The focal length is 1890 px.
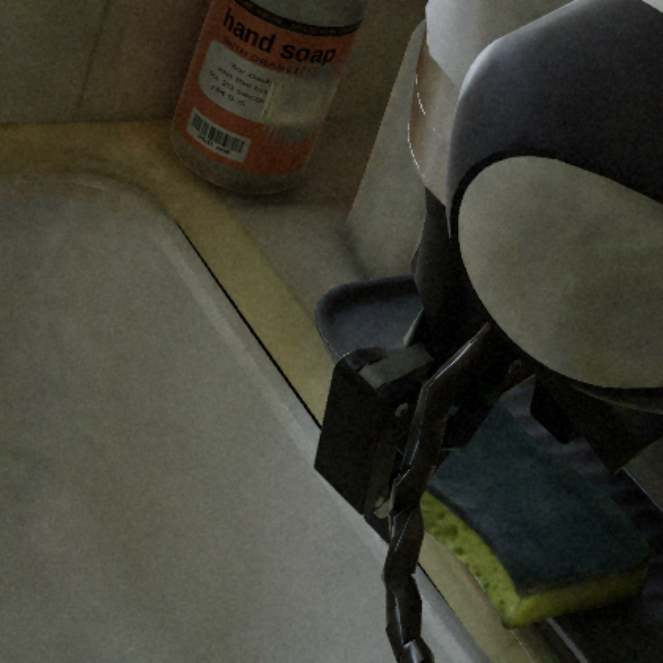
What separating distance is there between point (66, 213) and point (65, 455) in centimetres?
12.5

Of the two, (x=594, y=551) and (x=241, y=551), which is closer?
(x=594, y=551)

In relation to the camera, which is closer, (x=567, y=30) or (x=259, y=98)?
(x=567, y=30)

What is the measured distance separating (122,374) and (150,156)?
0.375ft

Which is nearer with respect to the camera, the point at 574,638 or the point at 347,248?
the point at 574,638

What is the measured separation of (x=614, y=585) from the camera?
71.6 centimetres

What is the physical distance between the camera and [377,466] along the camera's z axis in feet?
2.095

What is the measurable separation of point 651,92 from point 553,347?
0.224 ft

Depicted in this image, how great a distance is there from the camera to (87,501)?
3.183ft

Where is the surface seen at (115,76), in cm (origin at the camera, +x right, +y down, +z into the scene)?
(-11.0, -13.0, 96.1)

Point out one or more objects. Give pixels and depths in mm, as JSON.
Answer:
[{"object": "soap bottle", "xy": [262, 62], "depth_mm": 914}]

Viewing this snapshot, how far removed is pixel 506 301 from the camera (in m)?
0.440

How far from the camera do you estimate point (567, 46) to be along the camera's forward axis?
416 mm

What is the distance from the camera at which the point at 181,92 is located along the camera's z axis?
0.965m

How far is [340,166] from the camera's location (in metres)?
1.016

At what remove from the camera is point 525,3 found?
1.691 feet

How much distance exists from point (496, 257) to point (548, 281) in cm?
1.5

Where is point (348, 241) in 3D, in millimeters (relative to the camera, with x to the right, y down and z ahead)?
(9, -45, 953)
